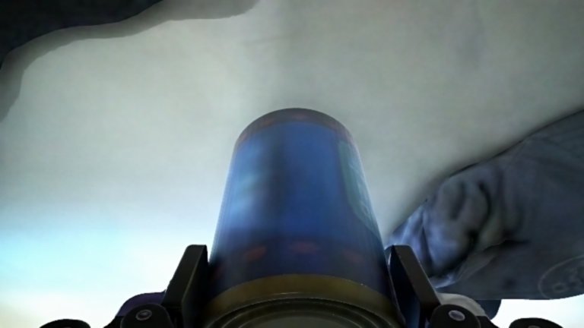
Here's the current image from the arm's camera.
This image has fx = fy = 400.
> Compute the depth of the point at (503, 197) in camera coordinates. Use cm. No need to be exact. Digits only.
25
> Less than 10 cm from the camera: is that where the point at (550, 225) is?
No.
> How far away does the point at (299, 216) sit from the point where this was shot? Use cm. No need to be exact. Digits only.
14
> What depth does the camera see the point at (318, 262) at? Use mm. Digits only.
120
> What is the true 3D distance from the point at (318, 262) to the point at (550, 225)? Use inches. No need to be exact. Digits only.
8
